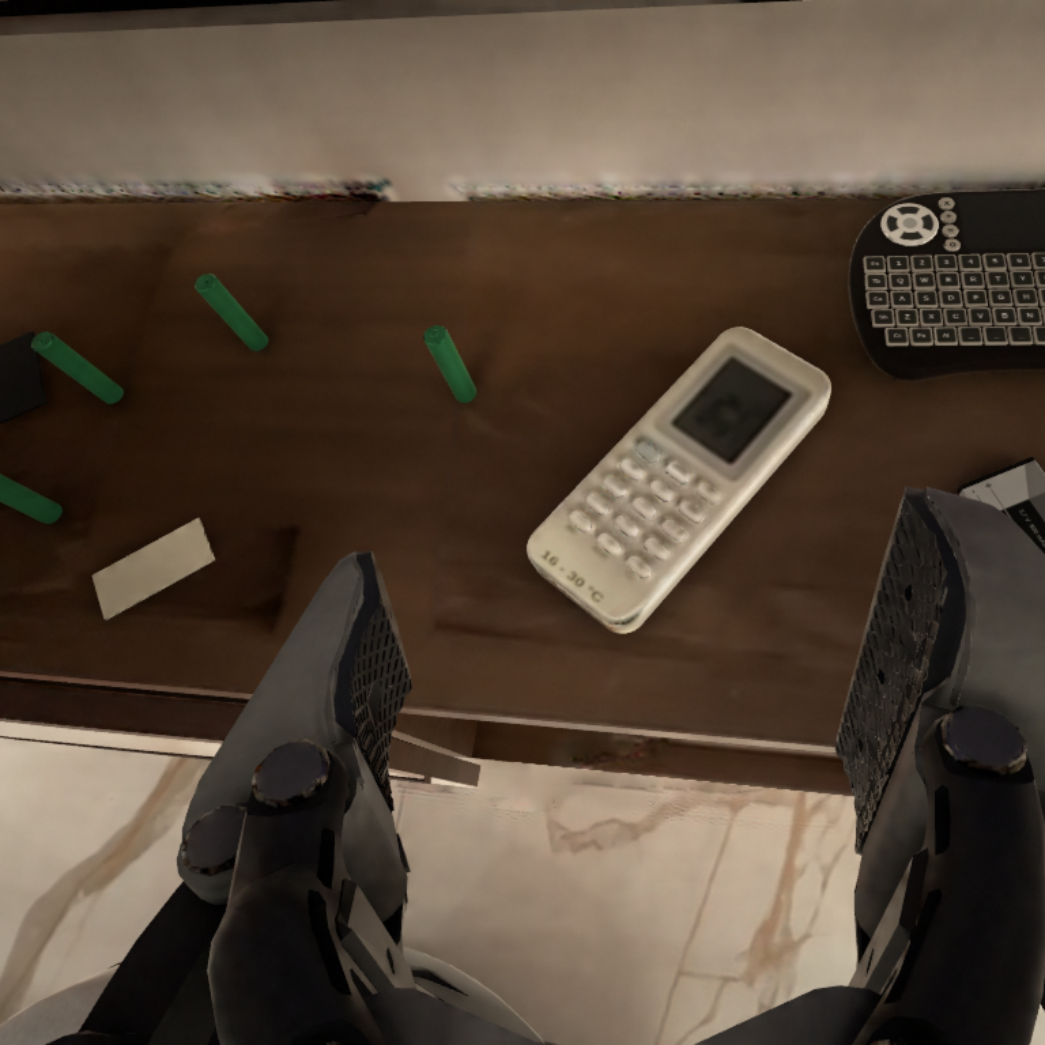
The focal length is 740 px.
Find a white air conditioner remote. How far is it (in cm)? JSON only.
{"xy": [645, 549], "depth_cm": 28.1}
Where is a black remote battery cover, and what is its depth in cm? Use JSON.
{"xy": [22, 388], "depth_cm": 37.0}
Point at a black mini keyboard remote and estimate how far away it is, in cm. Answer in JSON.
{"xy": [958, 295], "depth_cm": 31.0}
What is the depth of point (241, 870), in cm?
7.2
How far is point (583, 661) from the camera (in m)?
0.287
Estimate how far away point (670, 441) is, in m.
0.298
